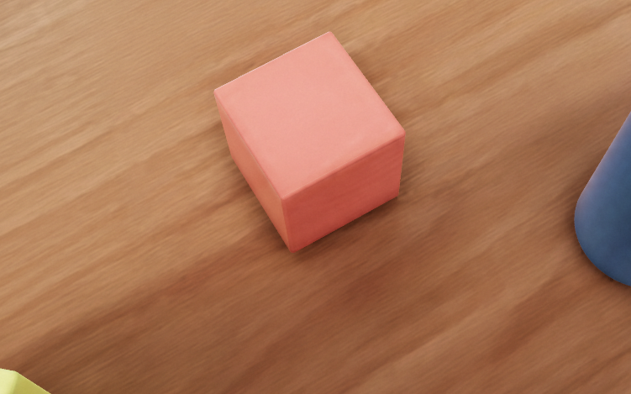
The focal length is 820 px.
### i need the depth for the red cube seen at (323, 171)
162 mm.

### If I'm looking through this camera, how far away is pixel (586, 237)?
180 mm.

### Which is closer to where the photo was taken from, pixel (601, 193) or pixel (109, 141)?
Pixel (601, 193).

### What depth would a depth sensor at the camera report for pixel (427, 156)?
196 mm.

### Of the two, pixel (186, 51) and pixel (329, 303), which one is farther back?
Pixel (186, 51).

### What's the depth of pixel (617, 56) in this frame?
206 mm.

